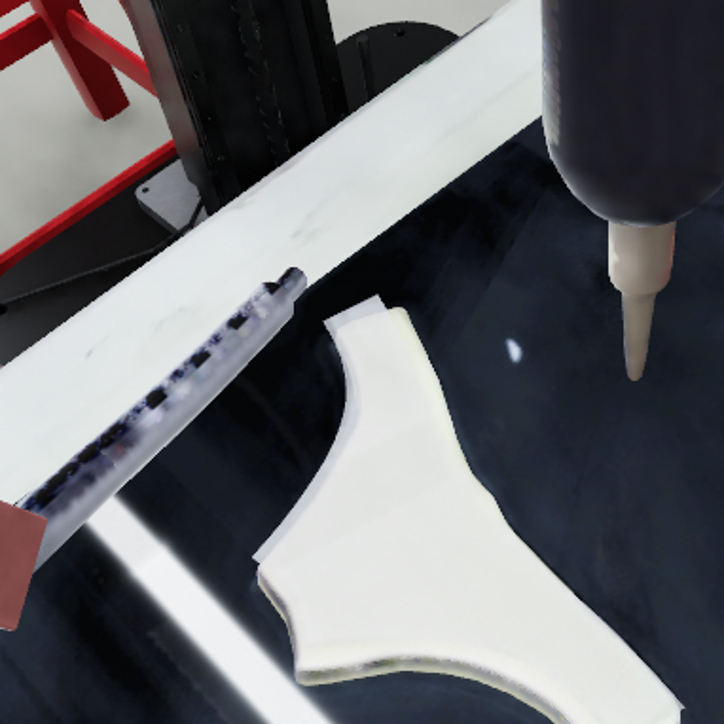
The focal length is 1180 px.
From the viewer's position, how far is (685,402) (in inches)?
12.09

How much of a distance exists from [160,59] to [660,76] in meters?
0.741

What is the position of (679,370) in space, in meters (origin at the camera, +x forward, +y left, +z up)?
(0.314, -0.086, -0.002)

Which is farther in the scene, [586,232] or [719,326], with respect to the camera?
[586,232]

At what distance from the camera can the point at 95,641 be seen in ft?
0.951

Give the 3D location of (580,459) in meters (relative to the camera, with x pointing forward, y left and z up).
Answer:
(0.301, -0.057, -0.025)

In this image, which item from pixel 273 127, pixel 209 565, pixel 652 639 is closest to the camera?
pixel 652 639

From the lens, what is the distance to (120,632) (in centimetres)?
29.0

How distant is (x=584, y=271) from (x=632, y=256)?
0.093 metres

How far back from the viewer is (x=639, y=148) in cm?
20.7

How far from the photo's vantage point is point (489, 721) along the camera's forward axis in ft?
0.859

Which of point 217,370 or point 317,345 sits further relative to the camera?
point 317,345

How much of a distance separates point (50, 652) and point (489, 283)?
15.7 centimetres

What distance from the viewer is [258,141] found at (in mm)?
1014

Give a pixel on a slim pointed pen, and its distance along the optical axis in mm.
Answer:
[99,478], 215 mm

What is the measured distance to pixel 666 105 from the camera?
0.654 feet

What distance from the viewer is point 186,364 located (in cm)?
23.8

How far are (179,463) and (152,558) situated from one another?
0.029m
